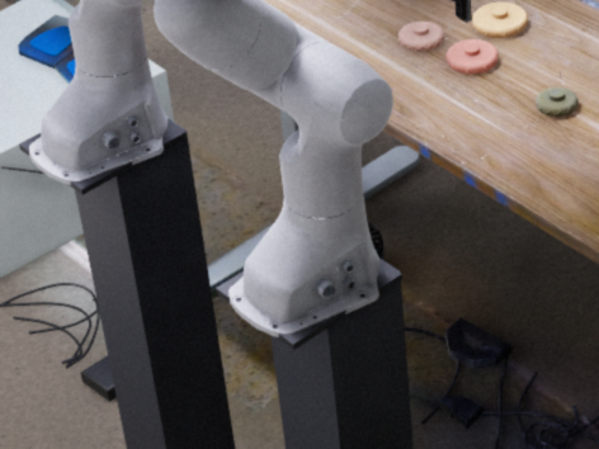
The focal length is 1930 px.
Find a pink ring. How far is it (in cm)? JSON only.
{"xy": [414, 34], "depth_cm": 320.9}
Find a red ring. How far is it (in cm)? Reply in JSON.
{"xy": [460, 61], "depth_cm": 313.9}
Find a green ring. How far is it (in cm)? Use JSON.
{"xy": [564, 98], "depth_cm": 303.5}
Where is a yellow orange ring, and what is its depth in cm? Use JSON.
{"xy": [485, 20], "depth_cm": 323.0}
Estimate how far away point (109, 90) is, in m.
2.946
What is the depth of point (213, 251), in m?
4.174
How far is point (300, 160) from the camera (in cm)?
257.3
